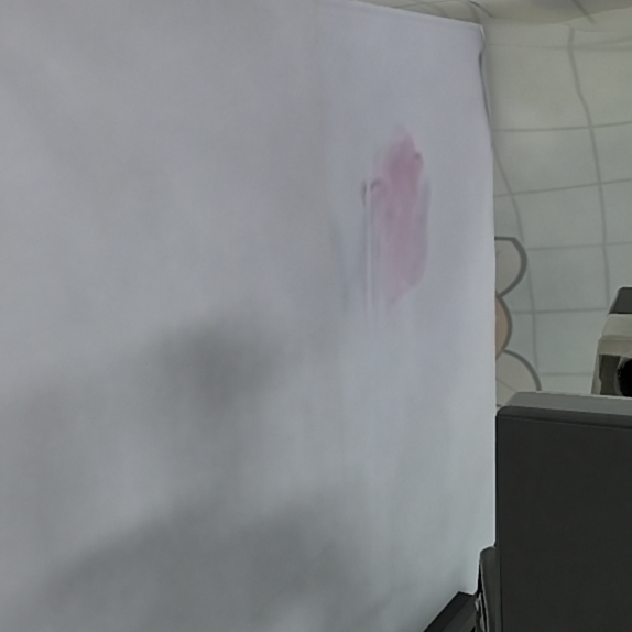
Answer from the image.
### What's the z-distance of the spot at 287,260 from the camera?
17.2 in

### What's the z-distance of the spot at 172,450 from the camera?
14.7 in

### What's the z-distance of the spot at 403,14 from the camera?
20.7 in

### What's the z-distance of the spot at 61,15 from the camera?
12.0 in

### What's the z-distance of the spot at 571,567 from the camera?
6.7 in

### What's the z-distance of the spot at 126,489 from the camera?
13.8 in

